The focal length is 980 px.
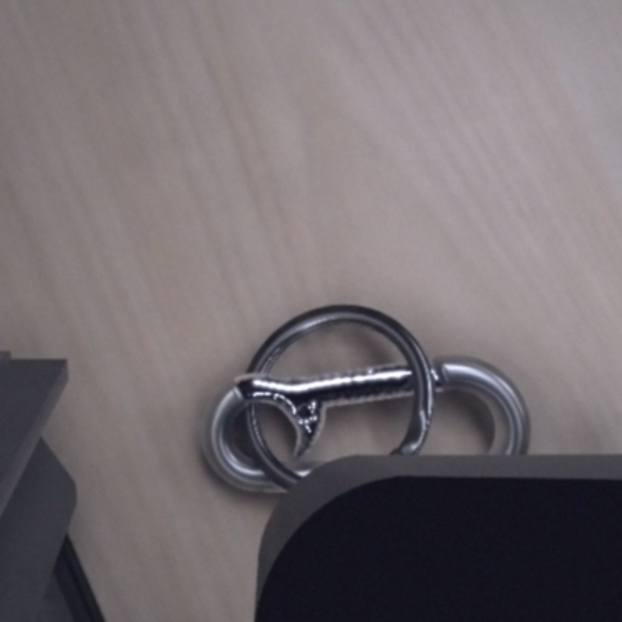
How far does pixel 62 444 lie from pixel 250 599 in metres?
0.038

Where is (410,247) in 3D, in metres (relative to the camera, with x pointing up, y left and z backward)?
(0.010, -0.016, -0.157)

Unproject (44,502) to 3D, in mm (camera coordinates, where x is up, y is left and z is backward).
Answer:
(-24, 33, -121)

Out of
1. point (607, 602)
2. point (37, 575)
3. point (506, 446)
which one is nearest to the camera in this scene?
point (607, 602)

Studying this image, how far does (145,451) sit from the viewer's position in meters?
0.152

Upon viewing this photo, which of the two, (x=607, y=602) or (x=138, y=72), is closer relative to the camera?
(x=607, y=602)

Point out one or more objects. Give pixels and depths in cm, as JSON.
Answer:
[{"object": "silver snap hook", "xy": [221, 448], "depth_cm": 14.5}]

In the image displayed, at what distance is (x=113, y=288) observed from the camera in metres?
0.154

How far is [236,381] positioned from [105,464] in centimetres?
2.6

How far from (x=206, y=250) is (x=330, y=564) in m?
0.131

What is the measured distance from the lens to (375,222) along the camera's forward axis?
0.157m

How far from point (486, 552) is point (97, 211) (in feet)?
0.447

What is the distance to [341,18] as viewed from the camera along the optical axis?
6.29 inches

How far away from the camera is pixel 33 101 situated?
0.157 meters

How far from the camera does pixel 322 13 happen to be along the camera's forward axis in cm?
16.0

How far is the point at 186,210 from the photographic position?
0.156m

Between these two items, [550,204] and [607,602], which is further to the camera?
[550,204]

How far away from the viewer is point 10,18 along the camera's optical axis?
6.22 inches
